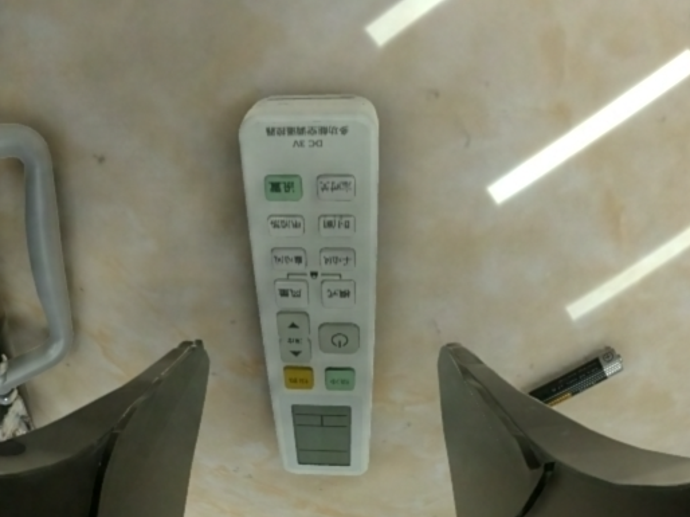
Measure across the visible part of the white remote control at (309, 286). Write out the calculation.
Physical span ≈ 3.5 cm
Opposite edges: (256, 286), (375, 286)
Span in the image = 375 − 256 = 119 px
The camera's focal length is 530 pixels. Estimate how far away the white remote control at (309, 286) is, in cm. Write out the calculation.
Distance = focal length × physical span ÷ span in the image = 530 × 3.5 ÷ 119 = 15.6 cm
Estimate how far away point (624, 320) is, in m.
0.177
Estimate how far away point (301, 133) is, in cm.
12.9
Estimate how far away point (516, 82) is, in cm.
13.7
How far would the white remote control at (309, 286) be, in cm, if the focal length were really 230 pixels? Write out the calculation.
Distance = focal length × physical span ÷ span in the image = 230 × 3.5 ÷ 119 = 6.8 cm
